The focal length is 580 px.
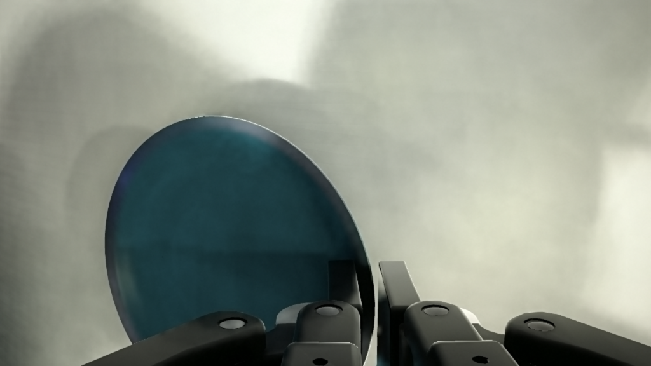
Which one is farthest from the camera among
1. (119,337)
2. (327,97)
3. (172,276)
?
(119,337)

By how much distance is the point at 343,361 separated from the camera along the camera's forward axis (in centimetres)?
8.4

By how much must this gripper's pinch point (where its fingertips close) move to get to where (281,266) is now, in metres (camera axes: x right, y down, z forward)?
(-0.024, -0.006, 0.015)

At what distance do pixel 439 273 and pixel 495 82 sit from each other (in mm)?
73

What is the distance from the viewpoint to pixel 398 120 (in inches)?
8.47

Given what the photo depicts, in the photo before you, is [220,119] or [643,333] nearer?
[220,119]

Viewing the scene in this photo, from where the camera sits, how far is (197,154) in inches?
7.12

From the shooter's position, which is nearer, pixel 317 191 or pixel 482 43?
pixel 317 191

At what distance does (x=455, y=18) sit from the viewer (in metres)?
0.206

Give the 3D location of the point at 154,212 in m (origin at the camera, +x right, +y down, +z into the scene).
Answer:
(-0.057, 0.010, 0.195)

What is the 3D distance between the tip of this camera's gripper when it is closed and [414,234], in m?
0.065

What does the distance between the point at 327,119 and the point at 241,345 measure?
5.16 inches

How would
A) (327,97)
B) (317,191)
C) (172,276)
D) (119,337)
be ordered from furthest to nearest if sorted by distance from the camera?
(119,337)
(327,97)
(172,276)
(317,191)

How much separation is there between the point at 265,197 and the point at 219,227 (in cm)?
2.1

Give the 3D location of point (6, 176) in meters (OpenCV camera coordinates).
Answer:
(-0.140, -0.003, 0.256)

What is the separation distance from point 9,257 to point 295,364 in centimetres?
22.5

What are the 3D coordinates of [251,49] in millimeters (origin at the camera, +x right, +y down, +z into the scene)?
(-28, -51, 224)

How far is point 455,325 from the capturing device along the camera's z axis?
4.16 inches

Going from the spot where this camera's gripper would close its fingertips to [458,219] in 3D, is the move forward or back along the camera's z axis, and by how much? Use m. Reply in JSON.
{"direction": "forward", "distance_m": 0.055}

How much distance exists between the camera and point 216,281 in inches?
7.39

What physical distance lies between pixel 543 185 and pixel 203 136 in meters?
0.119

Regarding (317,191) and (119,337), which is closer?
(317,191)

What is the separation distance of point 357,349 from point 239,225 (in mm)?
96

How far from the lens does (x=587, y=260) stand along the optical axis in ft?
0.679

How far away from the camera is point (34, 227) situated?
25.7 centimetres

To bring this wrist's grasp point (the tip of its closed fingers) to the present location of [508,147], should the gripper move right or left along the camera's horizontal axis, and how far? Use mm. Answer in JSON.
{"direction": "right", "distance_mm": 55}

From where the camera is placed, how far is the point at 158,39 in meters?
0.232
